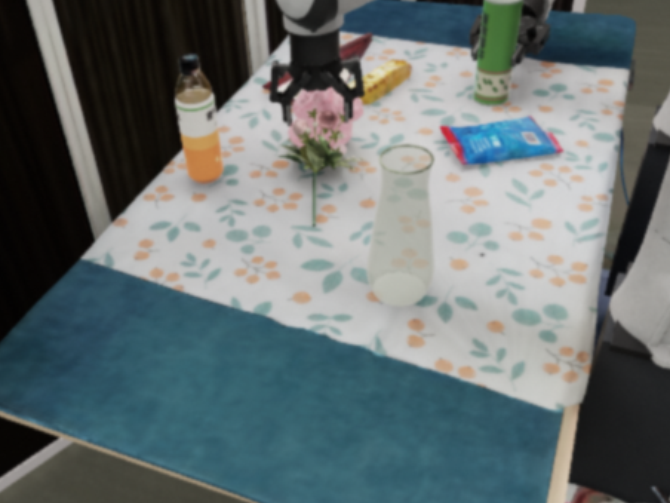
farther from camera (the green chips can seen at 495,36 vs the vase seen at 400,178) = green chips can
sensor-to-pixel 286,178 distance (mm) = 1264
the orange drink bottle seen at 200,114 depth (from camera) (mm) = 1175
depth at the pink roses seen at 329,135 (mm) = 1309
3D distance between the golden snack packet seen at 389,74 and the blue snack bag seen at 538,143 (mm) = 347
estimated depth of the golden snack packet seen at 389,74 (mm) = 1485
